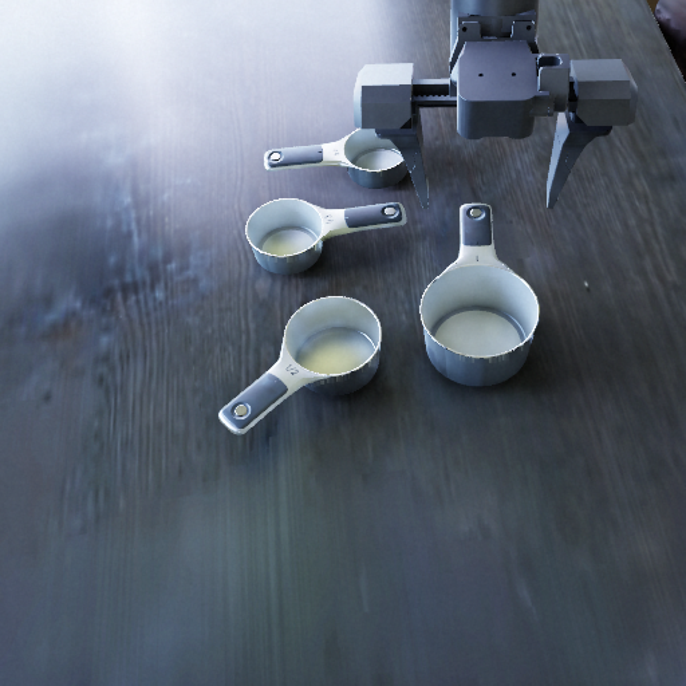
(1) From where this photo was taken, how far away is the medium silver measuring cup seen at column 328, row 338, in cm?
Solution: Estimated at 74 cm.
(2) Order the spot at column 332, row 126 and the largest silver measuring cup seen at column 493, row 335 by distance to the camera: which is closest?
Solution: Should be the largest silver measuring cup seen at column 493, row 335.
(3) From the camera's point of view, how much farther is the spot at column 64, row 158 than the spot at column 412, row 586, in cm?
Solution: The spot at column 64, row 158 is 27 cm farther back.
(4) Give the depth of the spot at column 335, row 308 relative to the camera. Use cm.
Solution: Roughly 73 cm.
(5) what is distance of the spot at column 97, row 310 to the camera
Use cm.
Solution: I'd say 78 cm.
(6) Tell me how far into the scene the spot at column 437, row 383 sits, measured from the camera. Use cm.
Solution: About 71 cm.
